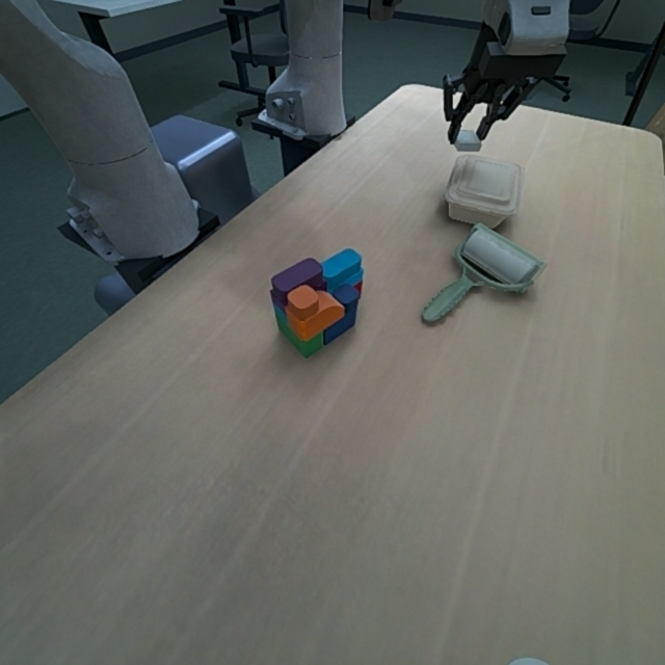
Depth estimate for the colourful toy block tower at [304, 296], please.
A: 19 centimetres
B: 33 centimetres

B

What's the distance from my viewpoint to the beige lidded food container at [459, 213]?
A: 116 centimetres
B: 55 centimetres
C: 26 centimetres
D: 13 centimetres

B

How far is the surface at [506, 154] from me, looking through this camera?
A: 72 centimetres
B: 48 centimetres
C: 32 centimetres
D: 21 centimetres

A

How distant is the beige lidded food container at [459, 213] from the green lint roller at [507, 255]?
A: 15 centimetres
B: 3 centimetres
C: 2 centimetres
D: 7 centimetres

A

